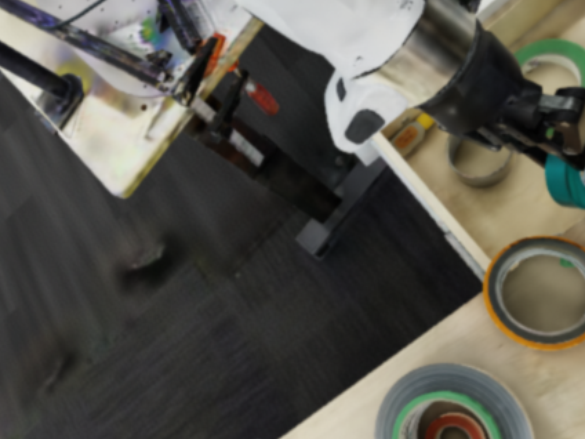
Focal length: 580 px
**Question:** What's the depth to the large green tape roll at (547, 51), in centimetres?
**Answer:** 74.1

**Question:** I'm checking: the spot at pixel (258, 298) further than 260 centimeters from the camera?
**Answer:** no

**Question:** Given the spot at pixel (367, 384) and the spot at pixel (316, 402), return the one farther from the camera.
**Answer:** spot at pixel (316, 402)

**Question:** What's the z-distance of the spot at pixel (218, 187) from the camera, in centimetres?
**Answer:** 178.5

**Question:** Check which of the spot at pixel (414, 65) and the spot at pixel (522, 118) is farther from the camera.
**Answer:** spot at pixel (522, 118)

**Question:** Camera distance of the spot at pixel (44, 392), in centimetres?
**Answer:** 187.4

